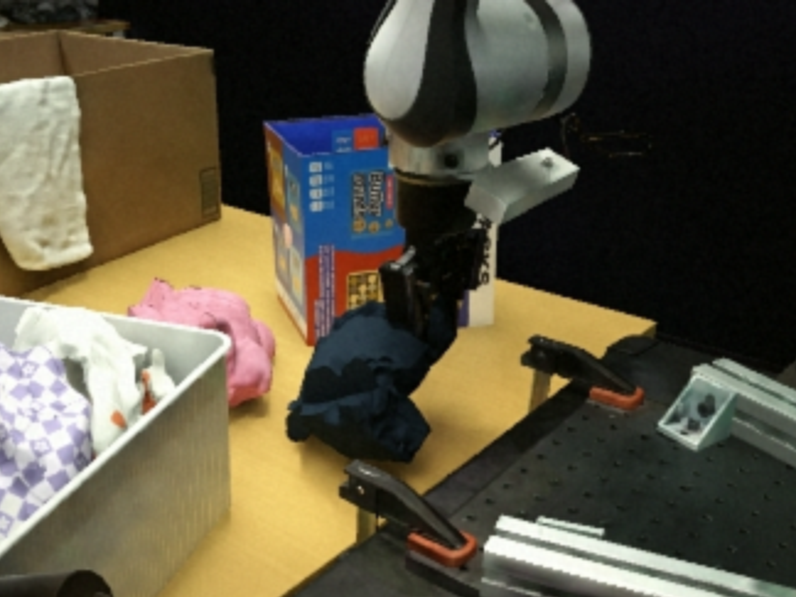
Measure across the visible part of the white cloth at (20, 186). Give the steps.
True span ≈ 23.1 cm
Edge pixels: (3, 83), (35, 270)
Apparent span = sqrt((35 - 3)^2 + (270 - 83)^2) = 190 px
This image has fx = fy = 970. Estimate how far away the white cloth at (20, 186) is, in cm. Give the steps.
Depth = focal length * true span / apparent span = 970 * 23.1 / 190 = 117.9 cm
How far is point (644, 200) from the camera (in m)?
2.597
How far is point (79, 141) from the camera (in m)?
1.301
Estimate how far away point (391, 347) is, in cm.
86.6
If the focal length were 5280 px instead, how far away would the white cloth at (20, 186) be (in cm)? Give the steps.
Depth = focal length * true span / apparent span = 5280 * 23.1 / 190 = 641.9 cm
